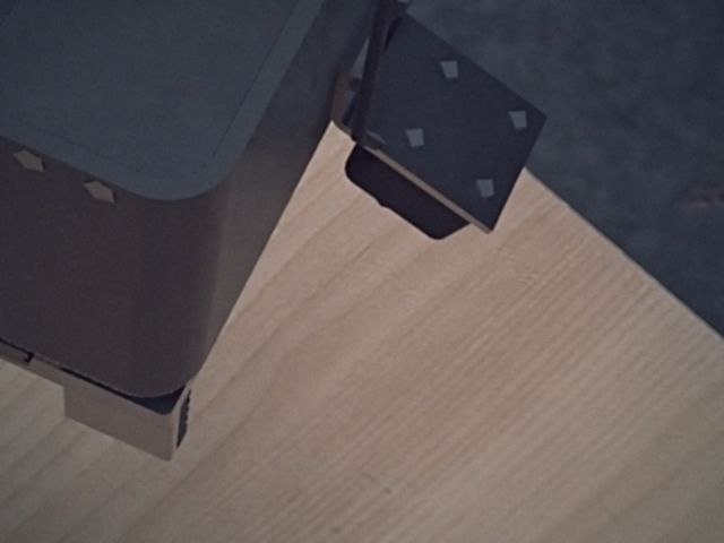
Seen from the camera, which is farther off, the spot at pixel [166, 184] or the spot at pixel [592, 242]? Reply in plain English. The spot at pixel [592, 242] sits farther back.
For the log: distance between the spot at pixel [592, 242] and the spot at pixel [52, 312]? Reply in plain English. Roughly 0.395 meters.
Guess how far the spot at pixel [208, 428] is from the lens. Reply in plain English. I'd say 0.826 meters.
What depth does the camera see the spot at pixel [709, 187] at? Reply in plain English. Depth: 1.573 meters.
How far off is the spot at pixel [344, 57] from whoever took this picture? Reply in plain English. It's roughly 0.507 meters from the lens.
